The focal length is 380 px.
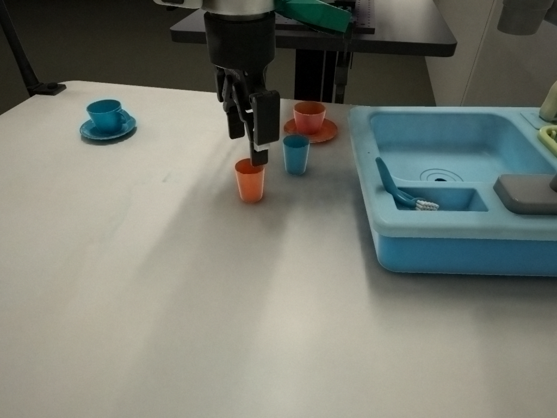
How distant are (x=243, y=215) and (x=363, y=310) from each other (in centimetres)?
20.7

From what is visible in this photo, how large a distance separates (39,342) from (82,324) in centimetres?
4.0

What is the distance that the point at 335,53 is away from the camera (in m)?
1.488

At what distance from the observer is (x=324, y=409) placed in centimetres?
32.6

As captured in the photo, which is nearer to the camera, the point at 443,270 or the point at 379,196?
the point at 379,196

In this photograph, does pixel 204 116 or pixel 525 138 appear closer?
pixel 525 138

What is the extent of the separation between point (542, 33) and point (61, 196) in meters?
1.343

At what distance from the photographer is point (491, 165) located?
549 mm

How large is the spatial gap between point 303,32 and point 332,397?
72.1 centimetres

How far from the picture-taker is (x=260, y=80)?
0.407m

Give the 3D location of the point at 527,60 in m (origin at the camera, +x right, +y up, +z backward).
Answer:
(0.792, 0.471, -1.194)

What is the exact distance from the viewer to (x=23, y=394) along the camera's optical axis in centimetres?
33.5

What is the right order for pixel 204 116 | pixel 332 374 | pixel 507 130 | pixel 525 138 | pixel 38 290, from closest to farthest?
pixel 332 374 → pixel 38 290 → pixel 525 138 → pixel 507 130 → pixel 204 116

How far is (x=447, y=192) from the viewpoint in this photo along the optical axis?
1.350 feet

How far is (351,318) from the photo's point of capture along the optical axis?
394 millimetres

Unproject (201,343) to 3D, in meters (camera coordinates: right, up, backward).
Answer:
(-0.076, -0.134, -0.373)

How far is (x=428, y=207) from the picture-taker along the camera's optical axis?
1.304ft
